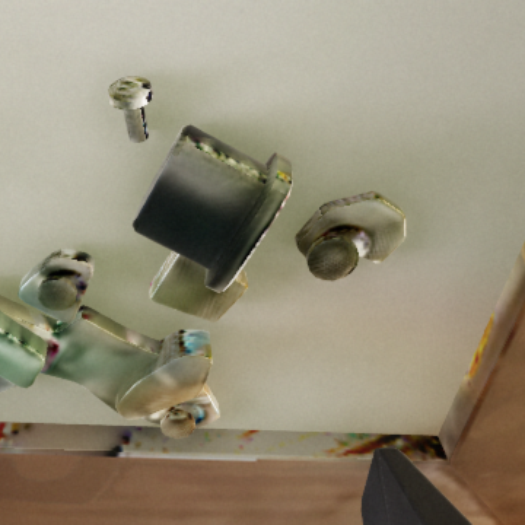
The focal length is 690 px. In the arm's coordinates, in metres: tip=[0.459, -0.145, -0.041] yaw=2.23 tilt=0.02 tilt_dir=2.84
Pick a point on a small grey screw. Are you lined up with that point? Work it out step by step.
Small grey screw: at (126, 92)
Going straight down, the gripper lands at: (167, 374)
Error right in the image: about -0.006 m
Error up in the image: about 0.049 m
Image right, in the arm's axes = (cos(yaw), sin(yaw)) = (cos(2.23), sin(2.23)) = (-0.612, 0.790)
Image up, in the arm's axes = (-sin(yaw), cos(yaw)) = (-0.790, -0.612)
Move = error right * image right + error up * image up = -0.006 * (-0.612, 0.790) + 0.049 * (-0.790, -0.612) = (-0.035, -0.035) m
New position = tip + move = (0.459, -0.145) + (-0.035, -0.035) = (0.424, -0.180) m
Distance to move = sqrt((-0.035)^2 + (-0.035)^2) = 0.049 m
Lined up (within 0.02 m)? 0.049 >= 0.02, so no
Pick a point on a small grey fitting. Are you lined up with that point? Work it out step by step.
Small grey fitting: at (343, 232)
Going straight down, the gripper lands at: (167, 374)
Error right in the image: about 0.027 m
Error up in the image: about 0.025 m
Image right, in the arm's axes = (cos(yaw), sin(yaw)) = (cos(2.23), sin(2.23)) = (-0.612, 0.790)
Image up, in the arm's axes = (-sin(yaw), cos(yaw)) = (-0.790, -0.612)
Move = error right * image right + error up * image up = 0.027 * (-0.612, 0.790) + 0.025 * (-0.790, -0.612) = (-0.036, 0.006) m
New position = tip + move = (0.459, -0.145) + (-0.036, 0.006) = (0.423, -0.139) m
Distance to move = sqrt((-0.036)^2 + 0.006^2) = 0.036 m
Lined up (within 0.02 m)? 0.036 >= 0.02, so no
